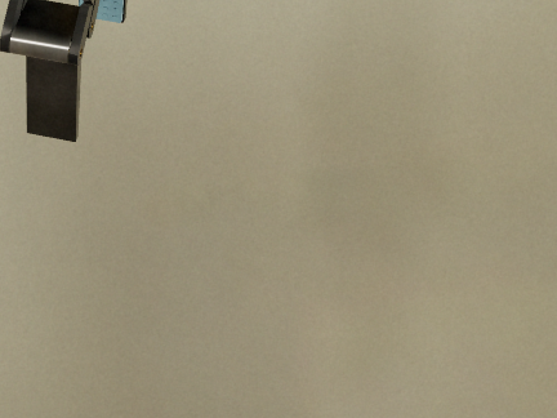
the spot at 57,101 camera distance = 85.2 cm
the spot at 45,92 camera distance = 84.9 cm
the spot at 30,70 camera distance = 84.1 cm
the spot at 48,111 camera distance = 85.7 cm
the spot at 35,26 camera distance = 80.8 cm
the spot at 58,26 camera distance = 80.9 cm
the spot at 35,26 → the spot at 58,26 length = 1.0 cm
